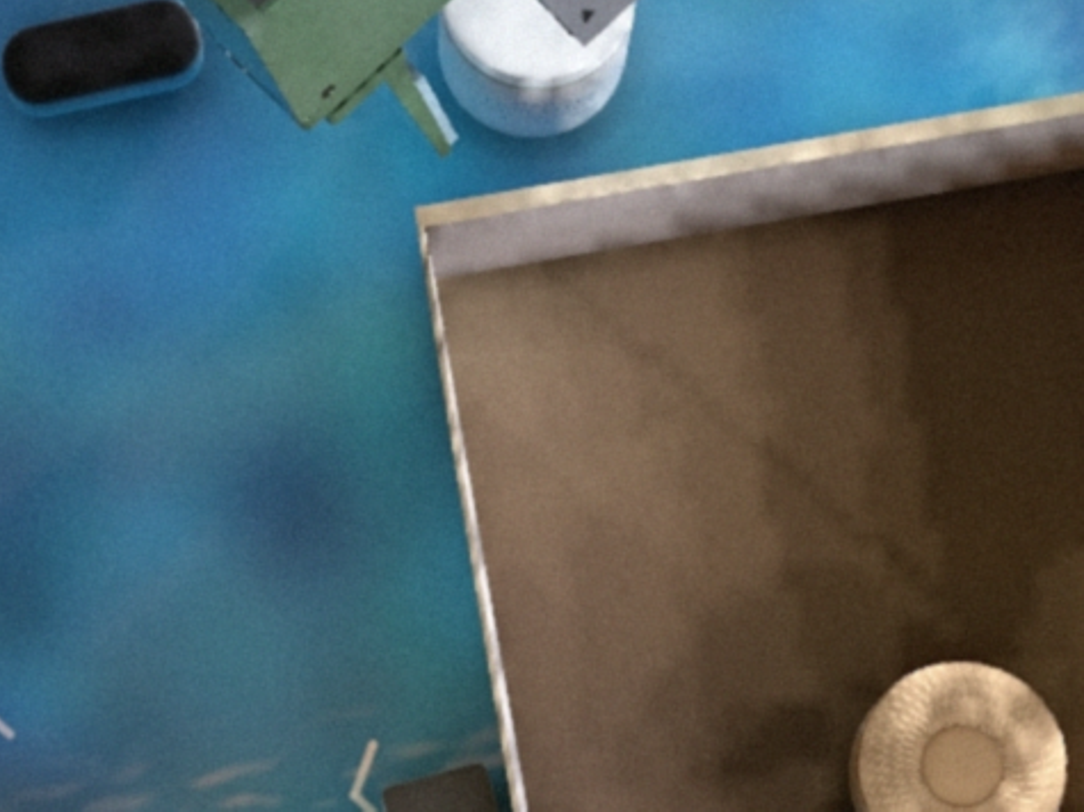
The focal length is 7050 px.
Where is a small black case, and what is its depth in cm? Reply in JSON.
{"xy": [58, 65], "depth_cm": 187.4}
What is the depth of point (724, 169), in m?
1.794
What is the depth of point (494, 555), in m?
1.889
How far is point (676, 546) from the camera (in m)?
1.888
